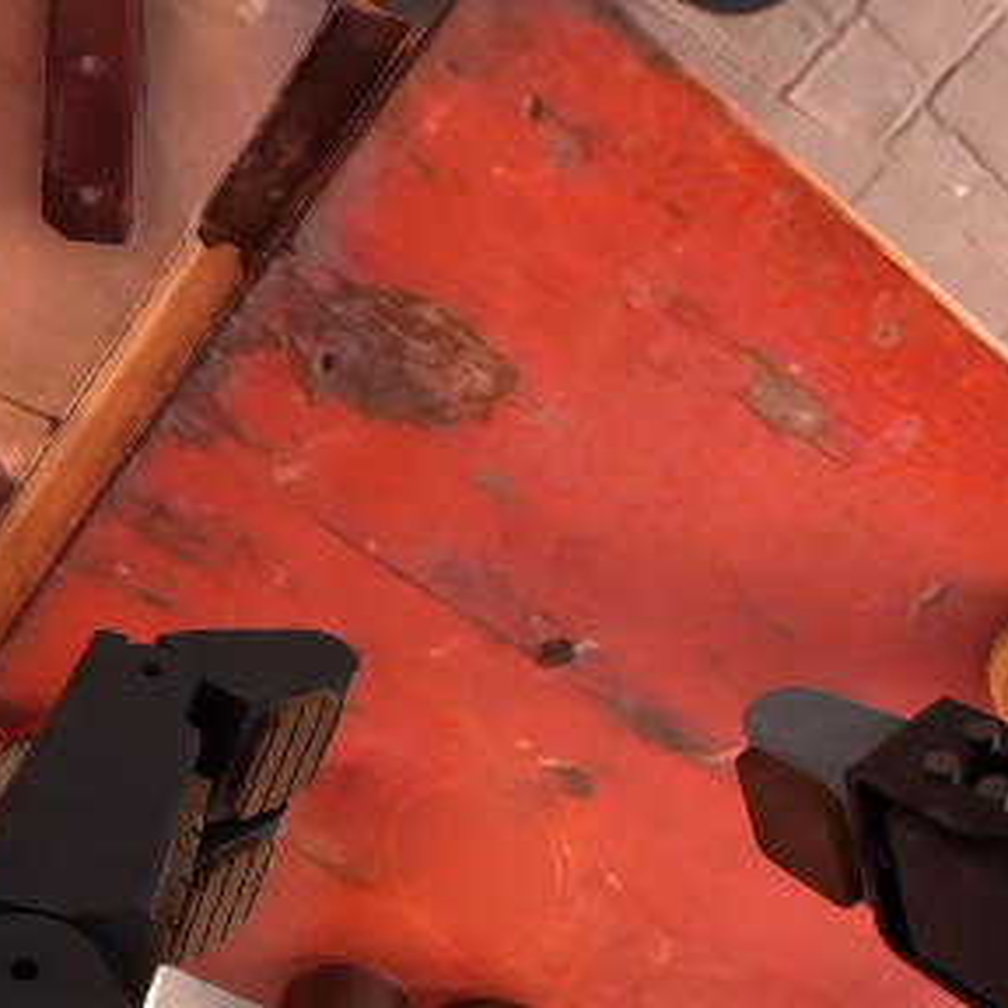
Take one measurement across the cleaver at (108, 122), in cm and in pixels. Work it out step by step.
Actual size ~ 3.1 cm
Opposite edges: (42, 122), (147, 122)
Apparent size = 147 - 42 = 105 px
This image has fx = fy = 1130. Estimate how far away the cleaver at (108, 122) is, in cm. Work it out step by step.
Depth = focal length * actual size / apparent size = 1130 * 3.1 / 105 = 33.4 cm
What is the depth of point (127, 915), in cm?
10.1
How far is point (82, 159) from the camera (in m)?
0.354
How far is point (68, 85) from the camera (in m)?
0.344
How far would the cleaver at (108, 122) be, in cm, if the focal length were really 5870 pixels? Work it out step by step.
Depth = focal length * actual size / apparent size = 5870 * 3.1 / 105 = 173.3 cm
